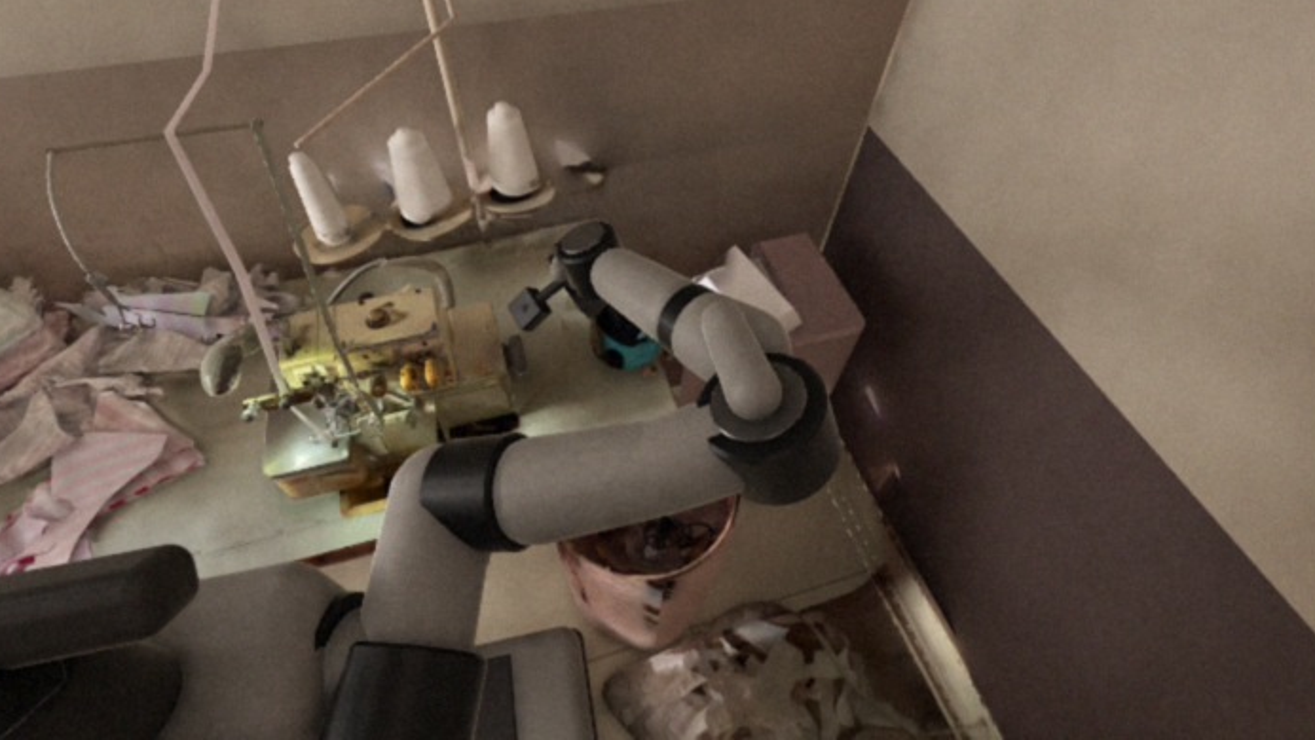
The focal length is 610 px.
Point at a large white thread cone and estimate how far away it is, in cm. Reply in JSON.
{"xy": [424, 183], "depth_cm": 91.7}
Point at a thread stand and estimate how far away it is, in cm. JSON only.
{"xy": [522, 203], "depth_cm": 101.5}
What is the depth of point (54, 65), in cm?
77.1
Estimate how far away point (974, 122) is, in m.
0.985
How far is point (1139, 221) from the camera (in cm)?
76.6
